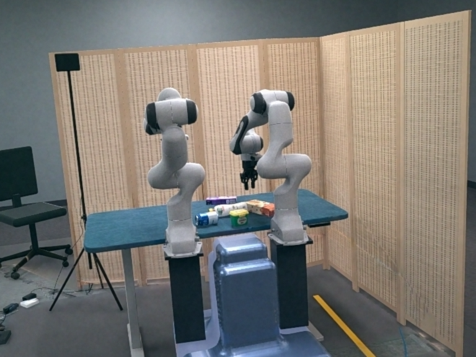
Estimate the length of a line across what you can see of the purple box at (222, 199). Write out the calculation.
Actual span ≈ 18.8 cm
Endpoints: (205, 201), (236, 199)
Span in the image = √((236 − 205)² + (201 − 199)²) = 31 px
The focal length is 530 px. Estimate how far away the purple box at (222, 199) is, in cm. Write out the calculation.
Depth = focal length × actual span ÷ span in the image = 530 × 18.8 ÷ 31 = 321.4 cm
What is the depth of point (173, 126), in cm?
215.8
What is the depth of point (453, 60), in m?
2.49
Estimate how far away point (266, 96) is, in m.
2.49
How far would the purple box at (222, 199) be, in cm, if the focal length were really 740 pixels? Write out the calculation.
Depth = focal length × actual span ÷ span in the image = 740 × 18.8 ÷ 31 = 448.8 cm
